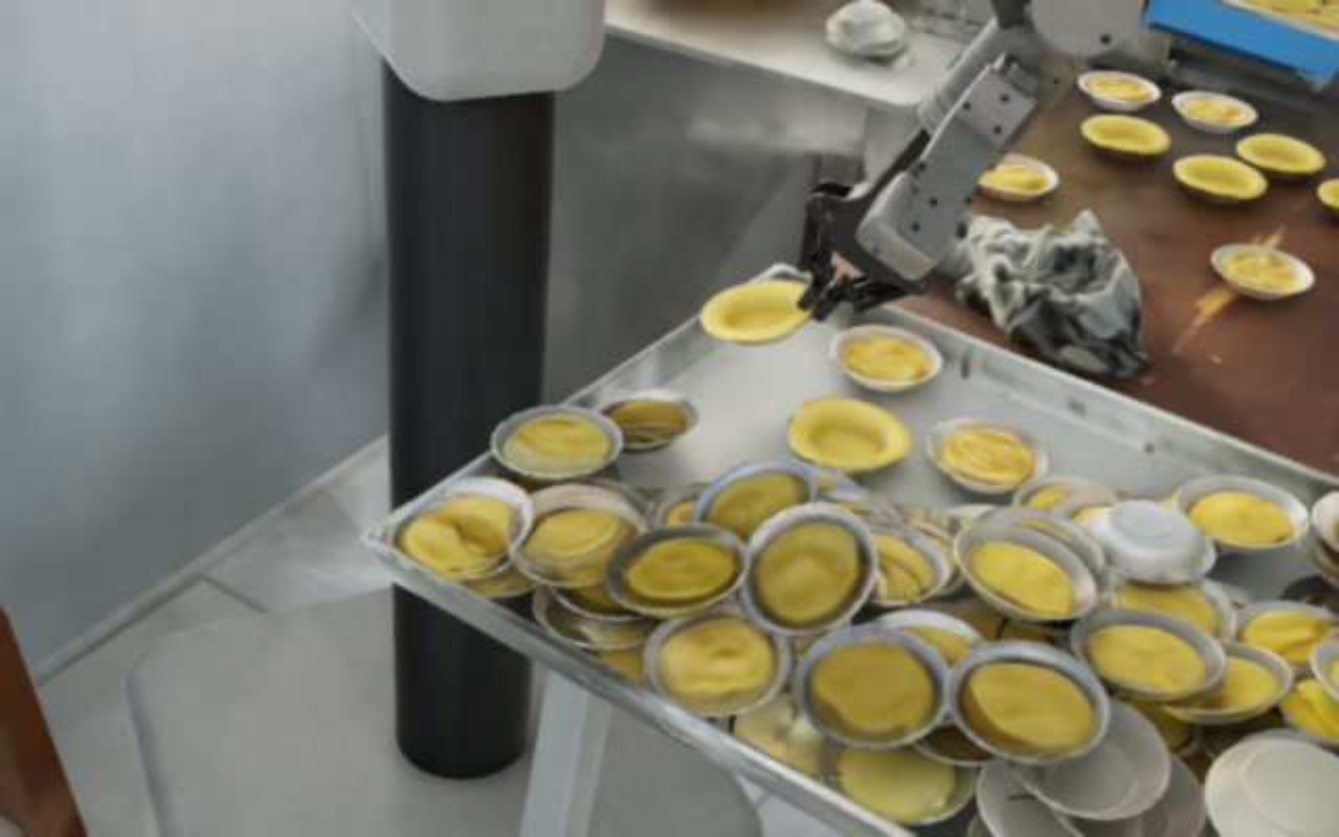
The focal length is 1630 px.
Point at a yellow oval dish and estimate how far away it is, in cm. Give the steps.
Location: (754, 319)
Endpoints: (701, 313), (813, 313)
Size in the image = 813 - 701 = 112 px
Physical size ~ 7.3 cm
Distance from the camera = focal length * physical size / size in the image = 1630 * 7.3 / 112 = 106.2 cm
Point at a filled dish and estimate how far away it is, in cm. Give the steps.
Location: (471, 526)
Endpoints: (454, 527), (533, 505)
Size in the image = sqrt((533 - 454)**2 + (527 - 505)**2) = 82 px
Physical size ~ 4.5 cm
Distance from the camera = focal length * physical size / size in the image = 1630 * 4.5 / 82 = 89.5 cm
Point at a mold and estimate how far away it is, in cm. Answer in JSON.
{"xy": [1132, 553], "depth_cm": 88.9}
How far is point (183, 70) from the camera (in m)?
1.844
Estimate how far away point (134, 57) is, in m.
1.781
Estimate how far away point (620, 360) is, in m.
1.876
